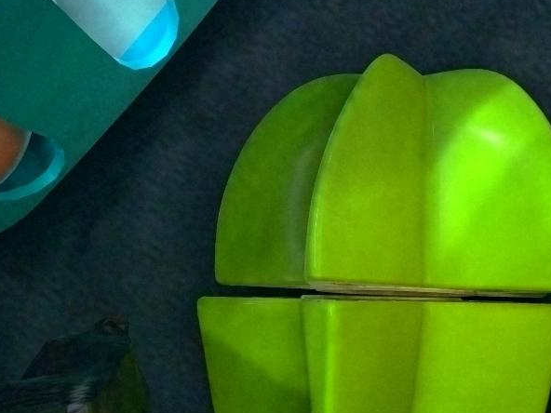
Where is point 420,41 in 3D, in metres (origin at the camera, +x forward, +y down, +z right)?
(0.189, -0.028, 0.024)

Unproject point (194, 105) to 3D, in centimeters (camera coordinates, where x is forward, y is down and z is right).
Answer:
(19.6, -1.7, -1.4)

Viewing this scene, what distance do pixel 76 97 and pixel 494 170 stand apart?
0.066 metres

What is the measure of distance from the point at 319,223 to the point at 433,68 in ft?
0.206

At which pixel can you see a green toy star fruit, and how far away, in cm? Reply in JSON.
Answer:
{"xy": [485, 156], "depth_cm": 14.4}

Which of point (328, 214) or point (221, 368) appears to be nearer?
point (328, 214)

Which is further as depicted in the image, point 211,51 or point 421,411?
point 211,51

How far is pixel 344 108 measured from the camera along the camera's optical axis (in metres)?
0.139

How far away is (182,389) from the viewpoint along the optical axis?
183mm

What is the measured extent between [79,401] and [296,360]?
0.035m

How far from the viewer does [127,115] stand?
7.82 inches

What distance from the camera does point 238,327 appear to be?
0.503ft

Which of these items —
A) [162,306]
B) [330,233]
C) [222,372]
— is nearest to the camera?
[330,233]

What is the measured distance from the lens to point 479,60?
0.185m

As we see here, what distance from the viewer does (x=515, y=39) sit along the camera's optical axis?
18.5cm

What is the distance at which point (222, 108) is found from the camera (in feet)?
0.638

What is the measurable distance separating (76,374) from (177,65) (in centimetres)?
7.8

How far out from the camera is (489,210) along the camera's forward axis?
0.142 meters
